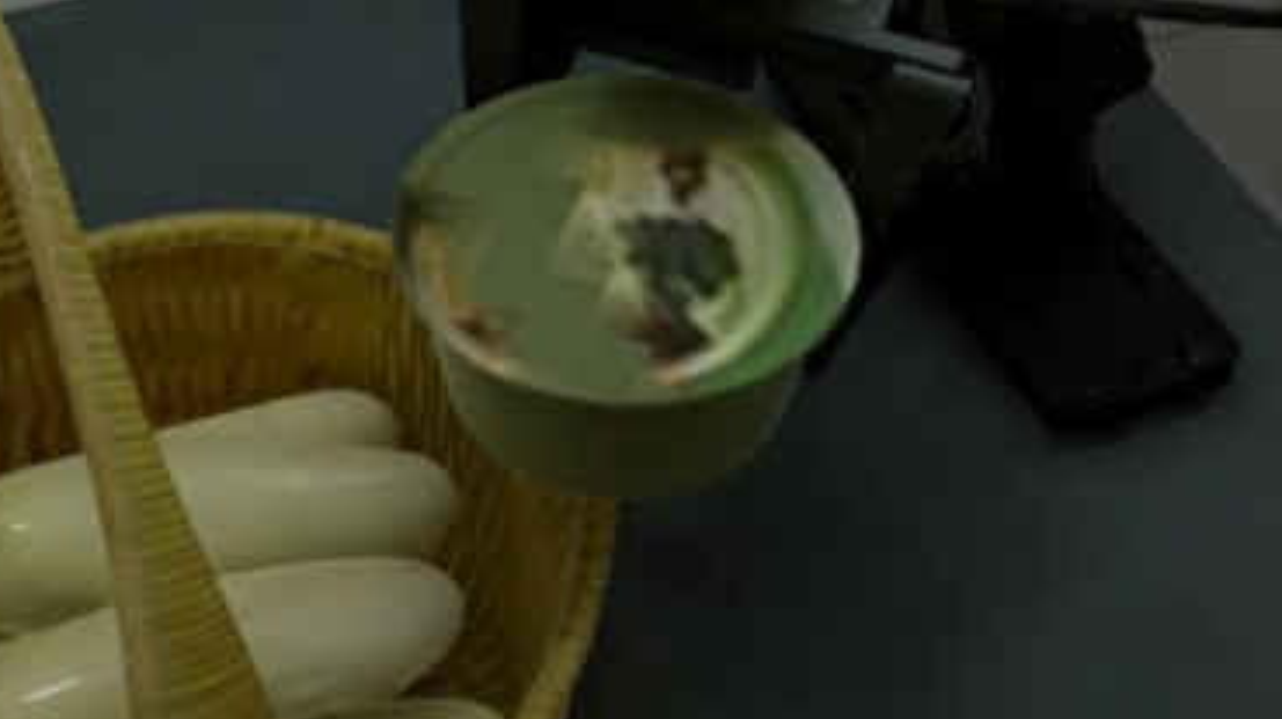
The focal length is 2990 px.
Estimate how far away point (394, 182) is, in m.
1.03
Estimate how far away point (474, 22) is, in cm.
77.8
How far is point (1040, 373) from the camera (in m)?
0.94
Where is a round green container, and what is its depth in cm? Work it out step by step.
Location: (644, 349)
Edge pixels: (413, 161), (794, 380)
Size in pixels = √((794 - 413)² + (380 - 161)²) = 439 px
True size ≈ 11.0 cm
Distance = focal length · true size / size in pixels = 2990 · 11.0 / 439 = 74.9 cm
